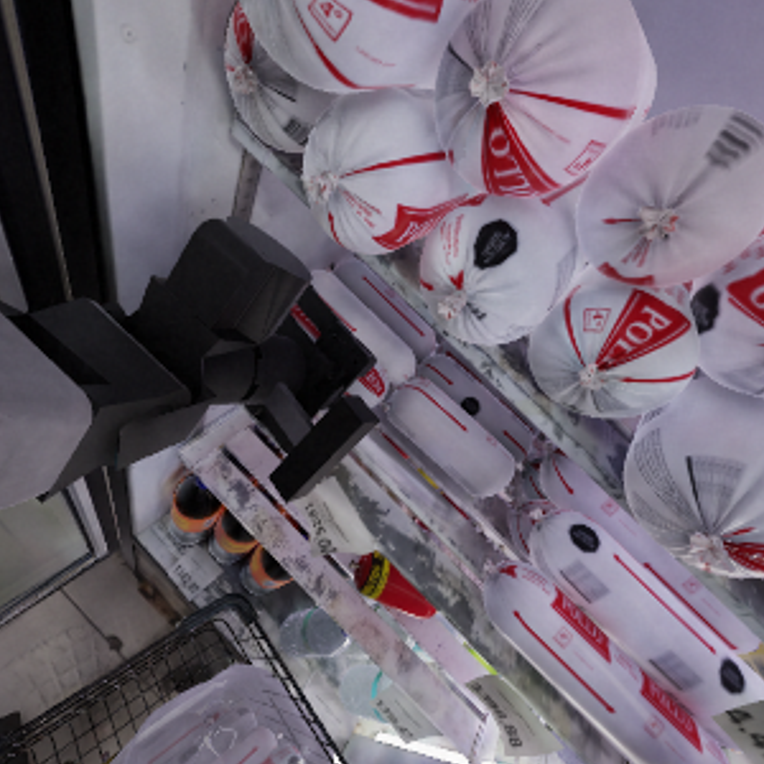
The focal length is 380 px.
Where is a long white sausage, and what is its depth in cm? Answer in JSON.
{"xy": [566, 538], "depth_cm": 35.3}
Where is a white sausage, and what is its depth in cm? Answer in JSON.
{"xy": [744, 459], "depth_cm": 15.0}
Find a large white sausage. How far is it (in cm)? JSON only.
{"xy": [635, 222], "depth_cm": 15.9}
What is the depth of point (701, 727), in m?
0.355
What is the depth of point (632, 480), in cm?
18.2
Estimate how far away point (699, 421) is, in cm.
16.7
